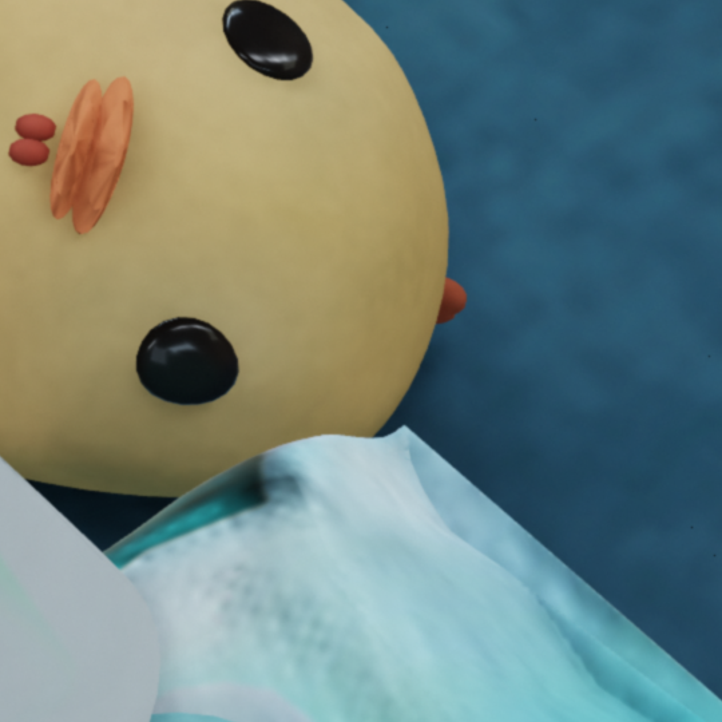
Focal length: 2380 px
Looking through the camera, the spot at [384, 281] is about 13.7 inches away.
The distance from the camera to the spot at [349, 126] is 13.6 inches.
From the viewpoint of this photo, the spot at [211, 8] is 13.5 inches away.
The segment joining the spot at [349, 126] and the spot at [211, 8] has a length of 1.0 inches.
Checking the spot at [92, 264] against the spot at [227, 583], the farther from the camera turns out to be the spot at [92, 264].
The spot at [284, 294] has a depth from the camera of 13.3 inches.
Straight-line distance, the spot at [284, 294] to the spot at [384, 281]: 0.7 inches.
